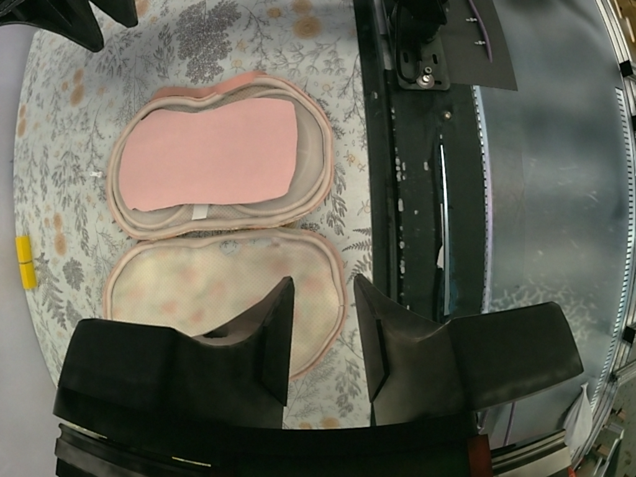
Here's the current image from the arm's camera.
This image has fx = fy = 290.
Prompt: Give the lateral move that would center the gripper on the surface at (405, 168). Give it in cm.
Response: 10.7 to the right

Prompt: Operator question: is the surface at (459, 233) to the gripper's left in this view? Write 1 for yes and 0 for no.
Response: 0

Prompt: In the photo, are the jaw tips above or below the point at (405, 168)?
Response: below

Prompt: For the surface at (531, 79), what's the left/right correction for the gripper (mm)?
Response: 316 to the right

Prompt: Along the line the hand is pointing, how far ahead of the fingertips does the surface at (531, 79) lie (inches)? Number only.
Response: 11.6

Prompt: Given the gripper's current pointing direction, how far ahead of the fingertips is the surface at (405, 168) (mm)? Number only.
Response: 204

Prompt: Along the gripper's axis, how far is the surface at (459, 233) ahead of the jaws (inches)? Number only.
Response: 5.7

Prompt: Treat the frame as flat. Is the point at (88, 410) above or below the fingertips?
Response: below

